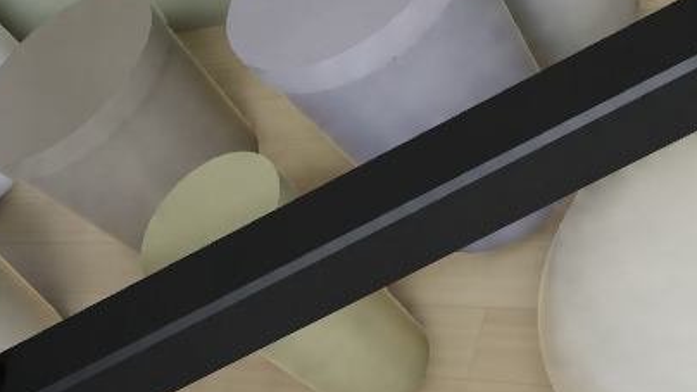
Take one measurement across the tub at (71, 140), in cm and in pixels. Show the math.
Real span ≈ 11.0 cm
Opposite edges: (32, 188), (190, 53)
Span in pixels = √((190 − 32)² + (188 − 53)²) = 208 px
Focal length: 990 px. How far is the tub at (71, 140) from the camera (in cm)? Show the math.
Depth = focal length × real span ÷ span in pixels = 990 × 11.0 ÷ 208 = 52.4 cm
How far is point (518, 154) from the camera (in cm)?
21.8
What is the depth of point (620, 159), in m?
0.226
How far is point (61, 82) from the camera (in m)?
0.532
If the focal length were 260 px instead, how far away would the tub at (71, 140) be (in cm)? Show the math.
Depth = focal length × real span ÷ span in pixels = 260 × 11.0 ÷ 208 = 13.8 cm
